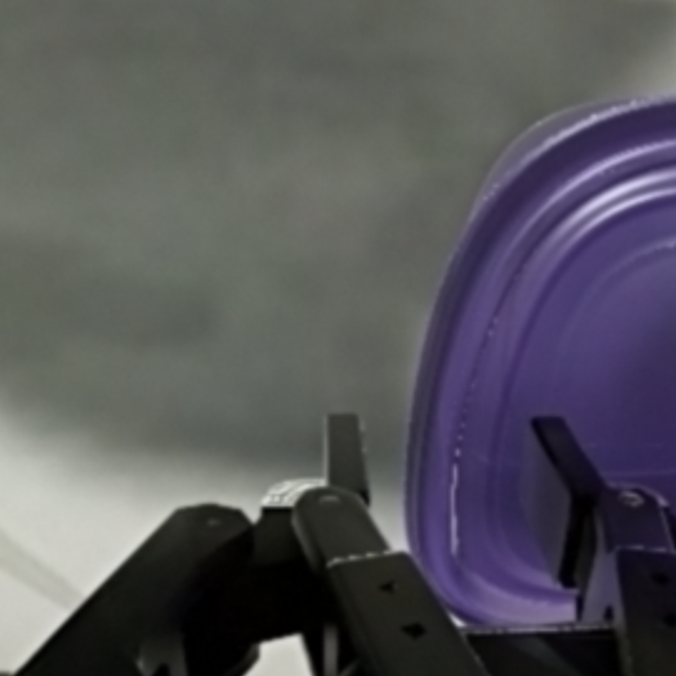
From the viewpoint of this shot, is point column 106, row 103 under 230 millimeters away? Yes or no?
yes
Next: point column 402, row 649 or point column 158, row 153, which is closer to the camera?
point column 402, row 649
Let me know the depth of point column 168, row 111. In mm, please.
189 millimeters
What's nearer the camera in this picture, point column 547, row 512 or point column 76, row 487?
point column 547, row 512
